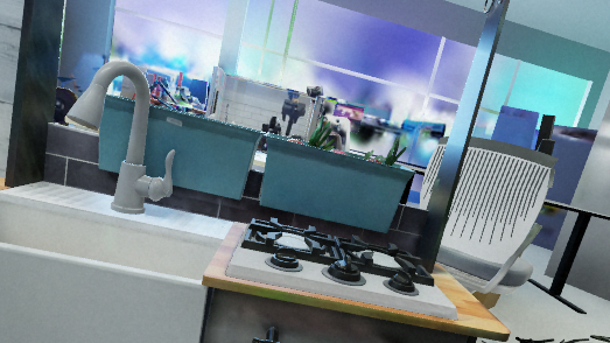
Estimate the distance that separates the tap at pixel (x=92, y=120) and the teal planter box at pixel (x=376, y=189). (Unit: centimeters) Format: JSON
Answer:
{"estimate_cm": 43.2}
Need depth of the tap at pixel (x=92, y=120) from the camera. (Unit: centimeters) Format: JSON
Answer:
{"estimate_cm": 55.5}
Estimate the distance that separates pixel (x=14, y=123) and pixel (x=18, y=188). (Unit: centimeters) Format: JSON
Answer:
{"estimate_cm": 9.6}
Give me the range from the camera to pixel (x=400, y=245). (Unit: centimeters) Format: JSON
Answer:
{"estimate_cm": 75.6}
